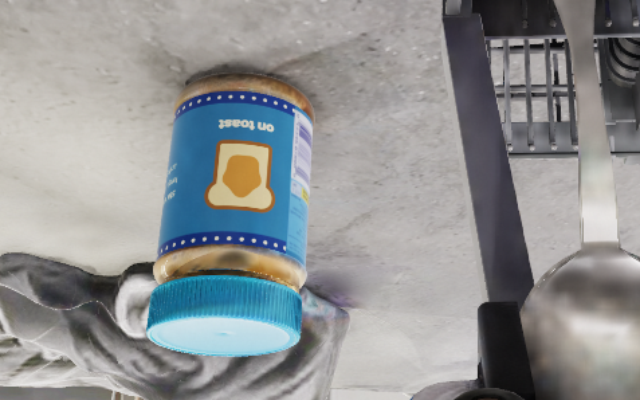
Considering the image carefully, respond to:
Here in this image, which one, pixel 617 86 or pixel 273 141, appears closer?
pixel 617 86

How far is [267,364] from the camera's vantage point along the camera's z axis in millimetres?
822

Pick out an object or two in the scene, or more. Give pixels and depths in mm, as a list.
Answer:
- peanut butter jar (230,128): 454 mm

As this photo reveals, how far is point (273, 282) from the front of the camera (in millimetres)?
432

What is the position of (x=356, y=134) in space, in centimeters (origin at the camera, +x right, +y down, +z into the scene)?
(2.1, -3.9, 53.4)

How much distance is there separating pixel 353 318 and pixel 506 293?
72.0 centimetres

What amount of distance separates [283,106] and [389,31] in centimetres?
7.1

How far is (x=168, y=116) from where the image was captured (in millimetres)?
522

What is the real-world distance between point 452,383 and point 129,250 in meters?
0.61

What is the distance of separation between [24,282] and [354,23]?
40.8 cm

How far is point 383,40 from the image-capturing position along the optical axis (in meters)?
0.44

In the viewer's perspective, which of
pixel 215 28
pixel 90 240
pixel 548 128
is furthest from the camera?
pixel 90 240

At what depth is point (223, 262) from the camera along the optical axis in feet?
1.40

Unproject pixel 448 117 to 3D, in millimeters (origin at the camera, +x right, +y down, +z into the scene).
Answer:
(73, -47, 510)

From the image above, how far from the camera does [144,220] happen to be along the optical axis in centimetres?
66.8

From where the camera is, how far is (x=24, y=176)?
605 millimetres

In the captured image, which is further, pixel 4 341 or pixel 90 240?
pixel 4 341

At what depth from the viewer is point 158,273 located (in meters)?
0.45
